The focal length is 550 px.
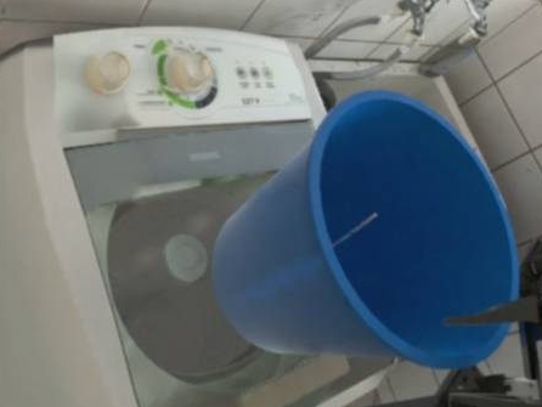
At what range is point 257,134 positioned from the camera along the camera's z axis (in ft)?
2.789

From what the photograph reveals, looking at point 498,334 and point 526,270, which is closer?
point 498,334

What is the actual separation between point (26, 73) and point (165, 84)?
187mm

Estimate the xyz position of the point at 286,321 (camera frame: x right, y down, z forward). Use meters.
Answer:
(0.016, 0.125, 0.599)

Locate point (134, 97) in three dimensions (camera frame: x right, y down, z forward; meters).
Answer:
(-0.187, -0.145, 0.735)

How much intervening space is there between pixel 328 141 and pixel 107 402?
15.01 inches

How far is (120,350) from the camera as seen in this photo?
62.8 cm

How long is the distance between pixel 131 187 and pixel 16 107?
169 millimetres

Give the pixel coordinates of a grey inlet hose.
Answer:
[376, 69]

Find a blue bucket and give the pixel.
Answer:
(408, 248)

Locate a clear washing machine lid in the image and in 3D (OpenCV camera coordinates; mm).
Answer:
(240, 386), at (-38, 224, 695)

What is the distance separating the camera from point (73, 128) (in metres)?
0.682

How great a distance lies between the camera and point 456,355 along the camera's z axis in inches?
20.94

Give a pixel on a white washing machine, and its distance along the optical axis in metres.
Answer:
[18, 397], 0.744 metres

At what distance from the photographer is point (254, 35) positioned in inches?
34.71

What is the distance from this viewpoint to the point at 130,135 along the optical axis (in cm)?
72.9

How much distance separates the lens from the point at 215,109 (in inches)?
32.04

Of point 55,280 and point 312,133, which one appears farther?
point 312,133

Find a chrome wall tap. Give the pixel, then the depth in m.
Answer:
[485, 0], 1.055 m

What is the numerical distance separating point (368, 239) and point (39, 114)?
18.43 inches

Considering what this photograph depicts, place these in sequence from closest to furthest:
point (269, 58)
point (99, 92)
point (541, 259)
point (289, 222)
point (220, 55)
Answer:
point (289, 222) < point (99, 92) < point (220, 55) < point (269, 58) < point (541, 259)

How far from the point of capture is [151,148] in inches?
29.09

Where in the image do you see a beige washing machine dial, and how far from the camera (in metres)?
(190, 71), 0.751 metres
